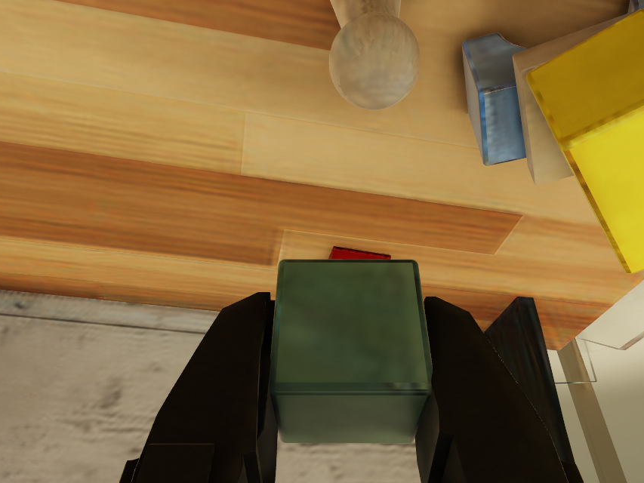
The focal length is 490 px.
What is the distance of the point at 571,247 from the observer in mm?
235

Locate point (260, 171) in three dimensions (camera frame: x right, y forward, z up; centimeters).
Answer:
(-2.5, 19.9, 2.8)

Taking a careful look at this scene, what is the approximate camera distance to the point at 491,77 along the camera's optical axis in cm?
13.9

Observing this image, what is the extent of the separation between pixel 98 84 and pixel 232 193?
65mm

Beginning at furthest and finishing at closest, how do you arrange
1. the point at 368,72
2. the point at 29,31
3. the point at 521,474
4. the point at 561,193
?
the point at 561,193
the point at 29,31
the point at 368,72
the point at 521,474

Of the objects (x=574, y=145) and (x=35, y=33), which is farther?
(x=35, y=33)

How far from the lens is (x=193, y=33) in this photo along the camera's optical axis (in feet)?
0.506

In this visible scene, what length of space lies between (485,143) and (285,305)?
0.090m

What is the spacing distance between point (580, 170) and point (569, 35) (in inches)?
1.54

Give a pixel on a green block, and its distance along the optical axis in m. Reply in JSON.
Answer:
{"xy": [370, 322], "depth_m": 0.093}

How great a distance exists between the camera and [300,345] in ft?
0.297

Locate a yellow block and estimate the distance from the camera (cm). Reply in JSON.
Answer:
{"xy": [642, 140], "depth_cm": 10.2}

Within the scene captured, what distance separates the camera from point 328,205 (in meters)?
0.213

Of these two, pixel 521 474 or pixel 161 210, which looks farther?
pixel 161 210

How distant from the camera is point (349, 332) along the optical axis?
0.302 feet

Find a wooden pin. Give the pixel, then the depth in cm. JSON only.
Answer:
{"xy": [380, 68], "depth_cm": 9.8}

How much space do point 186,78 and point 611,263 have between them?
0.218 meters

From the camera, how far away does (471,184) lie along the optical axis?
20.3cm

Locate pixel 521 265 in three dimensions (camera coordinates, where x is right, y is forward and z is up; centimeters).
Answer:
(10.1, 24.6, -1.2)

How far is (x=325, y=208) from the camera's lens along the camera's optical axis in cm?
21.5
